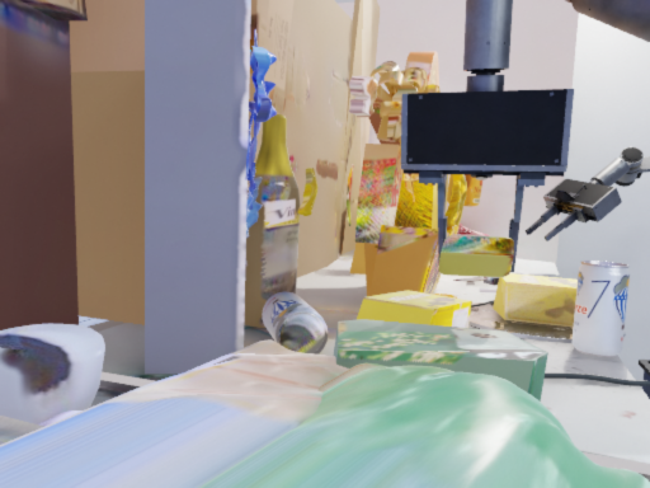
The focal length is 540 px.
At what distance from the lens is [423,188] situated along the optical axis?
0.90m

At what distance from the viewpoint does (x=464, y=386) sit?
0.28m

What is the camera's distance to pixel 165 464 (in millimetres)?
210

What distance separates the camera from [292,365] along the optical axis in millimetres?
387

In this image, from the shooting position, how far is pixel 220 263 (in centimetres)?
52.1

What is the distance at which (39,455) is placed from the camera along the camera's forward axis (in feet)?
0.66

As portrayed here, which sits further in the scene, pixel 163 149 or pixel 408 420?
pixel 163 149

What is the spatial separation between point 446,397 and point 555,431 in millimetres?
53

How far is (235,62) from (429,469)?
0.41m

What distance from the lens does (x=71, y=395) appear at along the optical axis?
1.389 feet

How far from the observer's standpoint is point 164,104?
1.632 ft

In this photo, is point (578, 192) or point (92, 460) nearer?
point (92, 460)

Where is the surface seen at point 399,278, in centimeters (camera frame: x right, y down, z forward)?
(11.6, 5.4, 83.9)

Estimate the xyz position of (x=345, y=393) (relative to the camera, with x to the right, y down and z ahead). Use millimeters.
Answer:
(11, 76, 276)

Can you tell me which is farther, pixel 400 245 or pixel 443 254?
pixel 400 245

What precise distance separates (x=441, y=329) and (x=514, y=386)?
0.673ft

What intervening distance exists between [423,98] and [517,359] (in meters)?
0.27
